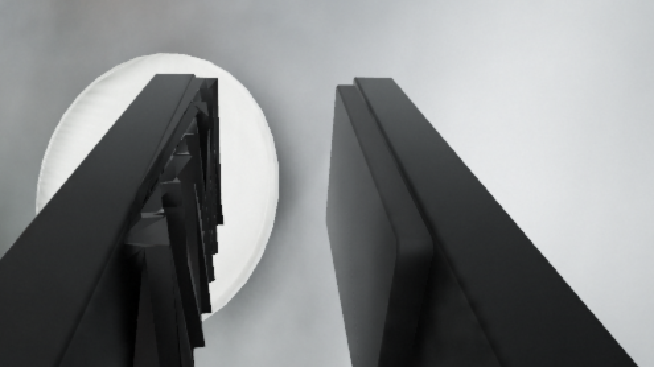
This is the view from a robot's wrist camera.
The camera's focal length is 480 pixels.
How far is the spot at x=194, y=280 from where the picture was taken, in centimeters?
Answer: Approx. 5.9 centimeters
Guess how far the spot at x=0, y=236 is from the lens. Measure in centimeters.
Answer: Approx. 17.3 centimeters
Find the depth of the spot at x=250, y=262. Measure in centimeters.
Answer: Approx. 11.0 centimeters
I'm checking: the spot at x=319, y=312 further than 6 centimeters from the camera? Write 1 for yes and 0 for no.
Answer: 1
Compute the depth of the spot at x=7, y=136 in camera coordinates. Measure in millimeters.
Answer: Approx. 180 millimeters
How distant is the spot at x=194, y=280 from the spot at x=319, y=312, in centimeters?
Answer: Approx. 8.2 centimeters
